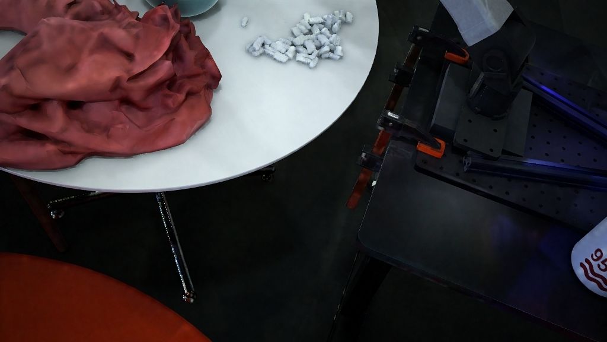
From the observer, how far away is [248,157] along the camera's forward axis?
0.951m

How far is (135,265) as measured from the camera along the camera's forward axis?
1.606 meters

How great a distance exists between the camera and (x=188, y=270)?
5.143 ft

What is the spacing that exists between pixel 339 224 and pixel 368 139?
346 millimetres

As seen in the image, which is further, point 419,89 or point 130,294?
point 130,294

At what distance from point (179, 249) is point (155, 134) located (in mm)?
738

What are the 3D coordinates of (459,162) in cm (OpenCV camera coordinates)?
(23.2, -1.2, 89.1)

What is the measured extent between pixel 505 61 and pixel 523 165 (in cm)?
16.1

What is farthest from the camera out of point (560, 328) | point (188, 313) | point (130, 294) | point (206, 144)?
point (188, 313)

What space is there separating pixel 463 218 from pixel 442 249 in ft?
0.214

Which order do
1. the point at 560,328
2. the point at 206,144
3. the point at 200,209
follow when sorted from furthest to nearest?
the point at 200,209 → the point at 206,144 → the point at 560,328

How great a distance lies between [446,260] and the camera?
2.644 ft

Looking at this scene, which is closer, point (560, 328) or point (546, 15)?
point (560, 328)

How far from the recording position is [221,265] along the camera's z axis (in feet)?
5.400

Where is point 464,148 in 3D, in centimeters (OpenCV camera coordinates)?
(23.4, -3.3, 87.3)

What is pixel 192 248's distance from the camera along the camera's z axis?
65.36 inches

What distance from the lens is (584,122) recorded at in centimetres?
94.8

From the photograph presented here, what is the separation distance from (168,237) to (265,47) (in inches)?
28.24

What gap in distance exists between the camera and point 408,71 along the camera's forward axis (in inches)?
41.86

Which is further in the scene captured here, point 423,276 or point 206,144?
point 206,144

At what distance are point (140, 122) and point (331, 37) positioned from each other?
0.393m

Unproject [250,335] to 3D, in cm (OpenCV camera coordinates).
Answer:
(-13.7, 42.3, 155.1)

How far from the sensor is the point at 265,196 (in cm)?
179.4
